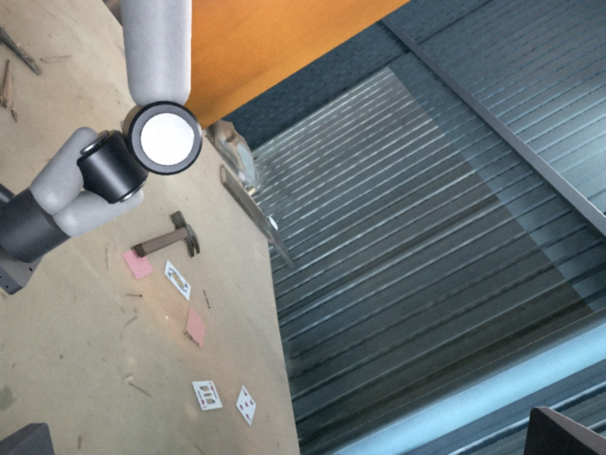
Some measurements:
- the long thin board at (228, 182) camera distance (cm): 206.0
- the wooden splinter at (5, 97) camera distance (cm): 102.7
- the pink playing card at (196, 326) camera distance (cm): 125.9
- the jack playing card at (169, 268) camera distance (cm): 128.6
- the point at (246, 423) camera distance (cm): 124.5
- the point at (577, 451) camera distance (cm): 9.2
